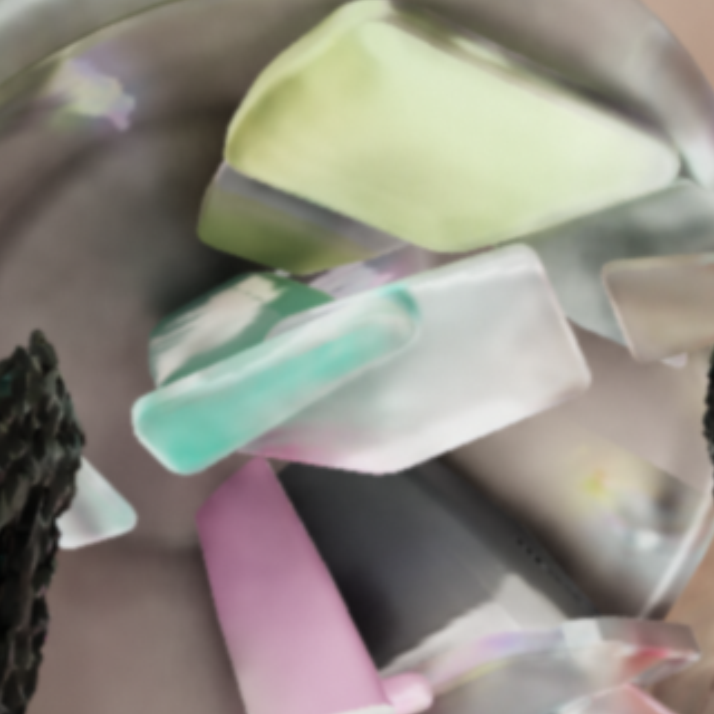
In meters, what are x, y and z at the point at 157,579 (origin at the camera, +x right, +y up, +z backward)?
(-0.037, -0.041, -0.244)

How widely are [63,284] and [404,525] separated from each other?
0.08 metres

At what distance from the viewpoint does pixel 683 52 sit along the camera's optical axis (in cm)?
18.3

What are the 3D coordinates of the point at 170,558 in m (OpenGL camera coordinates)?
(-0.035, -0.038, -0.246)

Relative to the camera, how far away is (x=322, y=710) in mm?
224

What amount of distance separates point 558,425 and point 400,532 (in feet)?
0.12

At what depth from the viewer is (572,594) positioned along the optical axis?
9.20 inches

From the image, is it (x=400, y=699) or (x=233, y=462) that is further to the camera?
(x=233, y=462)

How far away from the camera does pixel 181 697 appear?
0.24 m

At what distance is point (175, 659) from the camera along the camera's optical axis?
240mm

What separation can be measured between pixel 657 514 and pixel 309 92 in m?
0.11

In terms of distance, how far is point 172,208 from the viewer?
0.21 m

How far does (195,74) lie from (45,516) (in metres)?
0.08

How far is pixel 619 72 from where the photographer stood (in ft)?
0.60

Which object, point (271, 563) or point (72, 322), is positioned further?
point (271, 563)

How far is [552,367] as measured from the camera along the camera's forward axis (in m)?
0.20
